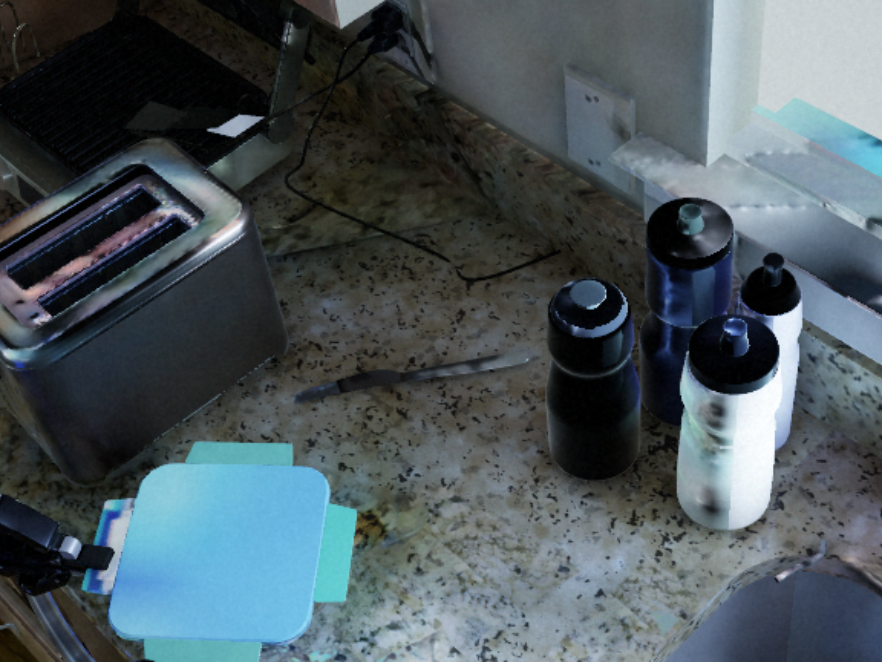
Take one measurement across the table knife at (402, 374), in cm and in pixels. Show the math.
Actual span ~ 23.3 cm
Opposite edges: (298, 393), (526, 353)
Span in the image = sqrt((526 - 298)**2 + (393 - 353)**2) = 231 px
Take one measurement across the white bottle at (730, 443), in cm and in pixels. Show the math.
Actual span ~ 8.0 cm
Opposite edges: (680, 439), (774, 447)
Span in the image = sqrt((774 - 680)**2 + (447 - 439)**2) = 94 px
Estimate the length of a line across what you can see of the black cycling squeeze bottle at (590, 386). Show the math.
Actual span ~ 8.4 cm
Opposite edges: (545, 386), (639, 386)
Span in the image = 639 - 545 = 94 px
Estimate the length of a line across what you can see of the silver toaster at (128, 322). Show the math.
Actual span ~ 25.3 cm
Opposite edges: (41, 199), (194, 415)
Span in the image = sqrt((194 - 41)**2 + (415 - 199)**2) = 265 px
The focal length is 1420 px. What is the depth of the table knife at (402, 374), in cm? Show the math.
Depth = focal length * actual span / span in the image = 1420 * 23.3 / 231 = 143.2 cm
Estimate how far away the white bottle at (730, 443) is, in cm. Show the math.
Depth = focal length * actual span / span in the image = 1420 * 8.0 / 94 = 120.9 cm
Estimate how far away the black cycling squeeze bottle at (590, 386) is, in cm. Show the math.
Depth = focal length * actual span / span in the image = 1420 * 8.4 / 94 = 126.9 cm
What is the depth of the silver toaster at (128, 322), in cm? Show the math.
Depth = focal length * actual span / span in the image = 1420 * 25.3 / 265 = 135.6 cm
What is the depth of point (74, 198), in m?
1.357
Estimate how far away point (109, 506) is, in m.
1.260
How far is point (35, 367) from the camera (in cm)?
123.4
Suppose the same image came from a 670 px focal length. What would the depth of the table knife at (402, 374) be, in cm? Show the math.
Depth = focal length * actual span / span in the image = 670 * 23.3 / 231 = 67.6 cm
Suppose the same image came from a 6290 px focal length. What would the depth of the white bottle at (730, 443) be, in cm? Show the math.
Depth = focal length * actual span / span in the image = 6290 * 8.0 / 94 = 535.3 cm
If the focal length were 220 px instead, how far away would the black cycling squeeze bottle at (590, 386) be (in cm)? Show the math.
Depth = focal length * actual span / span in the image = 220 * 8.4 / 94 = 19.7 cm
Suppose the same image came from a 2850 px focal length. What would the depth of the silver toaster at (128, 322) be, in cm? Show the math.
Depth = focal length * actual span / span in the image = 2850 * 25.3 / 265 = 272.1 cm
